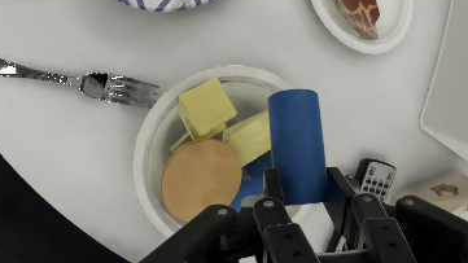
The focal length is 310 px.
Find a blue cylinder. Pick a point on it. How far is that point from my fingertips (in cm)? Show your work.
Where the fingertips would meet: pixel (299, 183), depth ≈ 16.7 cm
Blue cylinder: pixel (294, 143), depth ≈ 15.5 cm
Ahead = object depth - fingertip depth = 15.5 - 16.7 = -1.2 cm
Right of the fingertips ≈ -0.5 cm
Down from the fingertips ≈ -2.3 cm
Distance = √(ahead² + right² + down²) = √((-1.2)² + (-0.5)² + (-2.3)²) = 2.6 cm
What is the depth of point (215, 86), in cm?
20.9
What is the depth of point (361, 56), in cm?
31.9
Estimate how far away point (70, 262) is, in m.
0.973
